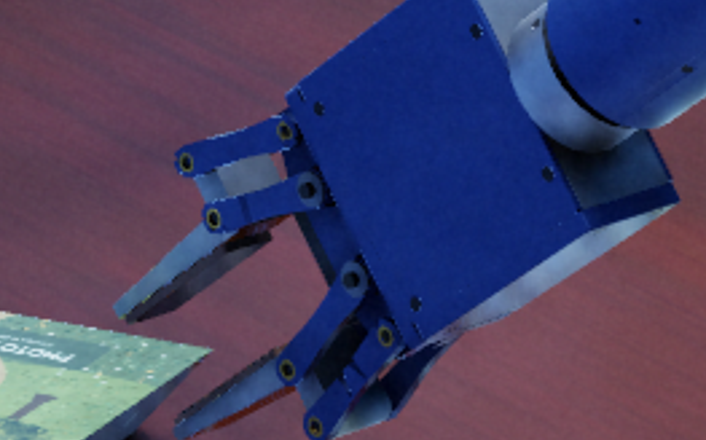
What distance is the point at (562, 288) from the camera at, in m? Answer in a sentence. The camera is separated from the point at (562, 288) by 1.6 metres.
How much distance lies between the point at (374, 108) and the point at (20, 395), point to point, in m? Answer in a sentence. The 3D distance between the point at (374, 108) and the point at (20, 395) comes to 0.2 metres.
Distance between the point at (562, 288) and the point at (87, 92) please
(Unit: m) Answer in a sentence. Taking depth into account, the point at (562, 288) and the point at (87, 92) are 0.2 metres apart.
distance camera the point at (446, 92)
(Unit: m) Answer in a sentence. In camera coordinates, the point at (446, 92) has a depth of 1.2 metres.
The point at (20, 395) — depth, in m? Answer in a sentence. The estimated depth of the point at (20, 395) from the camera is 1.4 metres.
